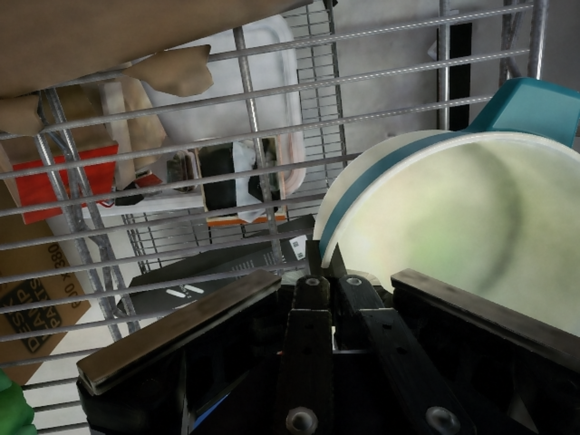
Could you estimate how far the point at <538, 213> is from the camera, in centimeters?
17.4 cm

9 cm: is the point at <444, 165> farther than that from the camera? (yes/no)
Yes

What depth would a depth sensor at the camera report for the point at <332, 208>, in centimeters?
15.5 cm

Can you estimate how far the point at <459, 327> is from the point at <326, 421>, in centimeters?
5.5 cm

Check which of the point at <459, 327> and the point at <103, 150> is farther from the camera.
The point at <103, 150>

